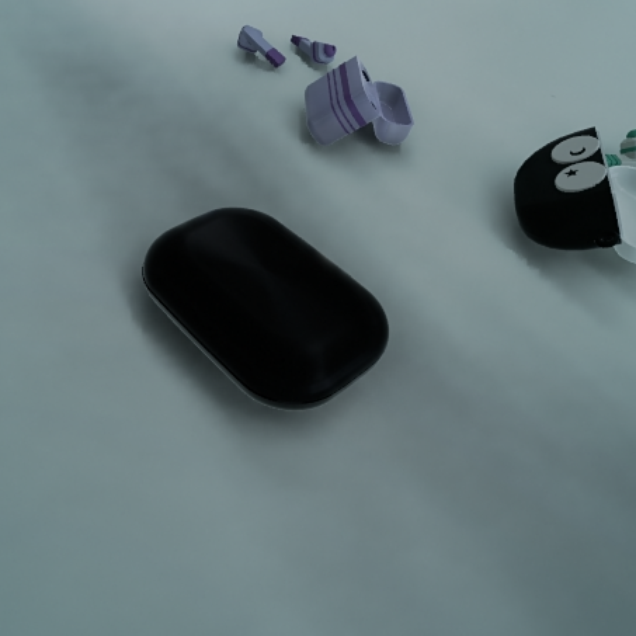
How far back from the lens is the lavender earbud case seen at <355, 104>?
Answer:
12 in
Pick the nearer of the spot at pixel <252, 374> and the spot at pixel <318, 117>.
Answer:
the spot at pixel <252, 374>
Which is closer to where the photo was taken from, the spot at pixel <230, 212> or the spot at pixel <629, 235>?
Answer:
the spot at pixel <230, 212>
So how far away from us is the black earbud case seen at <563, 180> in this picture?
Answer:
10 in
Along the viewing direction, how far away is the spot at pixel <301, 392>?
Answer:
7 in
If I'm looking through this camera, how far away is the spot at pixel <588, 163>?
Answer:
10 in
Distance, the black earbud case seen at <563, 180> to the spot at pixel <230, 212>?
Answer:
6 in
